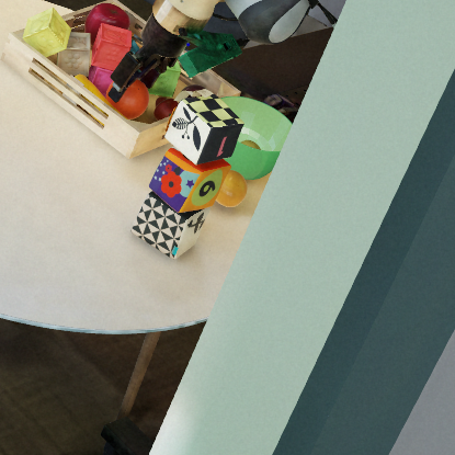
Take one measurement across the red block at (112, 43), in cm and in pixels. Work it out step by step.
Actual span ≈ 7.4 cm
Endpoints: (105, 68), (117, 27)
Apparent span = √((117 - 105)² + (68 - 27)²) = 43 px
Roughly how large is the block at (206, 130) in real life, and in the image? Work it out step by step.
Actual span ≈ 11.5 cm
Endpoints: (177, 105), (232, 153)
Apparent span = √((232 - 177)² + (153 - 105)²) = 73 px
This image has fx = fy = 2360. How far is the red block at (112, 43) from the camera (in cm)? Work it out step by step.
Depth = focal length · actual span / apparent span = 2360 · 7.4 / 43 = 406.1 cm
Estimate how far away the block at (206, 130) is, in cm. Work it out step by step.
Depth = focal length · actual span / apparent span = 2360 · 11.5 / 73 = 371.8 cm
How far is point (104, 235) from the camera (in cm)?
363.1
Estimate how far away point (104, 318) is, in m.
3.458
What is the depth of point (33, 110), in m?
3.853
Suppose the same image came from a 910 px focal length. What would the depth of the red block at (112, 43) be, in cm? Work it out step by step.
Depth = focal length · actual span / apparent span = 910 · 7.4 / 43 = 156.6 cm
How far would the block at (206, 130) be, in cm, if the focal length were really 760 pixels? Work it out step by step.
Depth = focal length · actual span / apparent span = 760 · 11.5 / 73 = 119.7 cm
